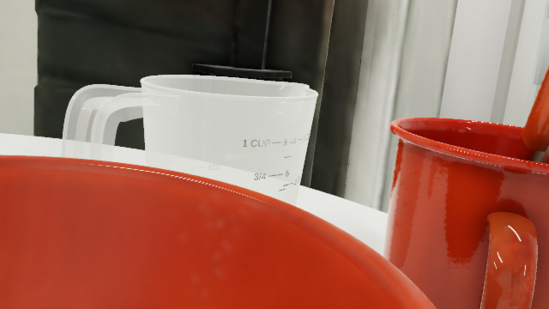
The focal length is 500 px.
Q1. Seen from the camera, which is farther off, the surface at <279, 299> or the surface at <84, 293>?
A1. The surface at <84, 293>.

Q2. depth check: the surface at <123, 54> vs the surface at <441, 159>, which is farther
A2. The surface at <123, 54>.

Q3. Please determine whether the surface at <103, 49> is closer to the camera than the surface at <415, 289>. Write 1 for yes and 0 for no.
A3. 0

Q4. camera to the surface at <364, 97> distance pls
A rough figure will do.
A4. Roughly 0.66 metres.

